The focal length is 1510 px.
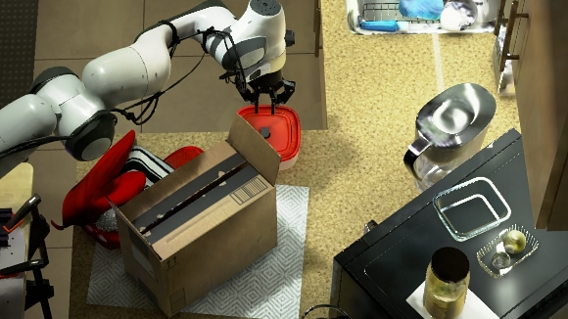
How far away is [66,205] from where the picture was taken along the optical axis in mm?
3460

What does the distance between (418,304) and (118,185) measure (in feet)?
2.627

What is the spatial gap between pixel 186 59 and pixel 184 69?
0.143 ft

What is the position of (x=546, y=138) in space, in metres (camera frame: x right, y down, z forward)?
(0.467, -0.037, 2.687)

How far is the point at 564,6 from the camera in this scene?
2.515 m

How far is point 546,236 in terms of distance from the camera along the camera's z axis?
3.156 meters

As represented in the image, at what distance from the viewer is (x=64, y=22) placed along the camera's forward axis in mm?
4925

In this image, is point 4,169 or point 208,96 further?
point 208,96

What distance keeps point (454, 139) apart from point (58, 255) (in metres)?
1.550

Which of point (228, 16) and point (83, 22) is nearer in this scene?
point (228, 16)

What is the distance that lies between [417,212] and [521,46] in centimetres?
46.4

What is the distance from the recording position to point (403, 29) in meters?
3.813

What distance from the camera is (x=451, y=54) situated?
3798mm

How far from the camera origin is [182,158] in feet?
11.746

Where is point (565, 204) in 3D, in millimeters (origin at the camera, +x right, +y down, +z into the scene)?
(509, 81, 2740)

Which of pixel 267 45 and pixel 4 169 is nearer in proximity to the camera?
pixel 4 169

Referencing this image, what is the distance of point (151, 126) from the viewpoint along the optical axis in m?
4.698
